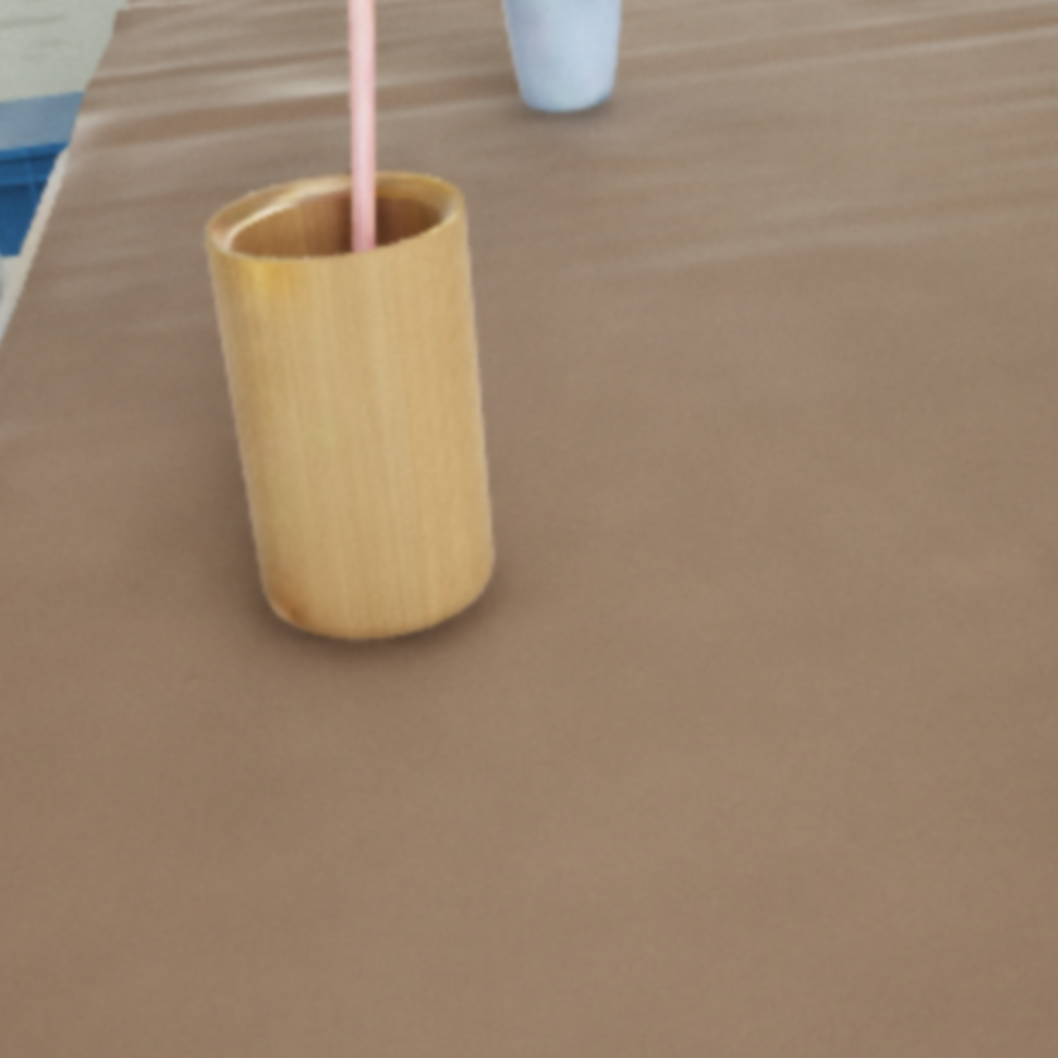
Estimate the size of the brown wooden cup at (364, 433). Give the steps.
Real size ≈ 15.0 cm
Edges: (327, 174), (393, 634)
Size in pixels = √((393 − 327)² + (634 − 174)²) = 465 px
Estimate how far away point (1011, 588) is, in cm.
54.4
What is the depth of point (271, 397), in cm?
52.2
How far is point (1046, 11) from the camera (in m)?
1.167
